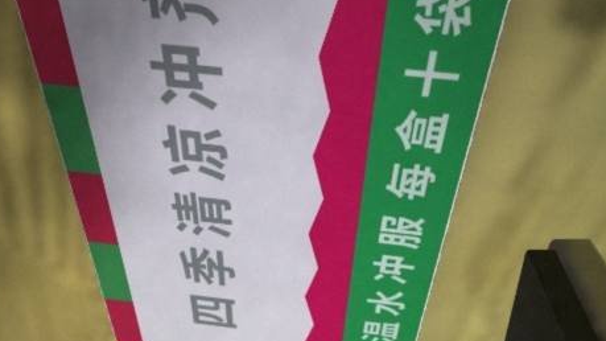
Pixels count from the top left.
Query: distance from camera to pixel [370, 278] in mm?
Result: ~164 millimeters
Query: Looking at this photo, what's the depth of pixel [82, 253] in mm?
Result: ~205 millimeters
Query: At what distance from the camera does pixel [427, 73] appear in mm?
Result: ~123 millimeters
Query: Say which is nearer to the lens: pixel [258, 116] or pixel [4, 278].
Result: pixel [258, 116]
Query: Looking at this photo, what's the depth of pixel [419, 151] in mm?
Result: ~136 millimeters
Query: What's the range from the camera to pixel [281, 319] in mm?
Result: ~180 millimeters
